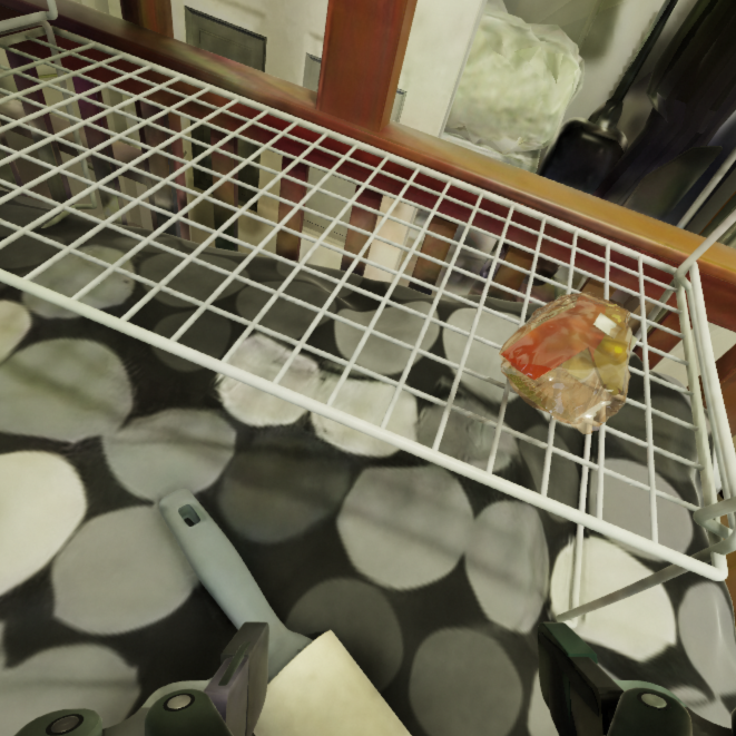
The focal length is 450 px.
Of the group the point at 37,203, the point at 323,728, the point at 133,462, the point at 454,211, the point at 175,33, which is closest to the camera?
the point at 323,728

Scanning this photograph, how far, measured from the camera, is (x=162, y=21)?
1.919ft

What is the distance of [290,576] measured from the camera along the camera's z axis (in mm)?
303

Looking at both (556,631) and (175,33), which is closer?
(556,631)

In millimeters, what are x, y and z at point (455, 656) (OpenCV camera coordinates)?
(57, 187, 290)

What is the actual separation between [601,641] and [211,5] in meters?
1.561

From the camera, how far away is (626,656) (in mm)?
329

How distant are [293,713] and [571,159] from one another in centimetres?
190.7

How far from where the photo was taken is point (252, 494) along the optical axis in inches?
13.44

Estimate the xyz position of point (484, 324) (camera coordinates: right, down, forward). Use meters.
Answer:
(0.120, -0.044, 0.460)

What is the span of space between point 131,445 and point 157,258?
0.730 feet

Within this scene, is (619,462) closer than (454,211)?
Yes

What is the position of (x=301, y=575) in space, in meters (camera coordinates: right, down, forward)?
(-0.044, 0.139, 0.303)

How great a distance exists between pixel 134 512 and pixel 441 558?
0.214m

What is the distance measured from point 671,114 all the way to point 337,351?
1.544 meters

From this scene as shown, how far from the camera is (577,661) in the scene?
10.8 cm

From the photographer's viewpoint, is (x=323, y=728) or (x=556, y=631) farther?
(x=323, y=728)

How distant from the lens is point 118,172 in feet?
0.944

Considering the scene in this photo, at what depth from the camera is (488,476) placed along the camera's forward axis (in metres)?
0.204

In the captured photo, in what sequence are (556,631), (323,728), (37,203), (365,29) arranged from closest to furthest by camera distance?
1. (556,631)
2. (323,728)
3. (365,29)
4. (37,203)

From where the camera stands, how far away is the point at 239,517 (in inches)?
13.08

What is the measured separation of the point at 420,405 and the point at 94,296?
0.995 ft

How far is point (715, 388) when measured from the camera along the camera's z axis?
247 mm
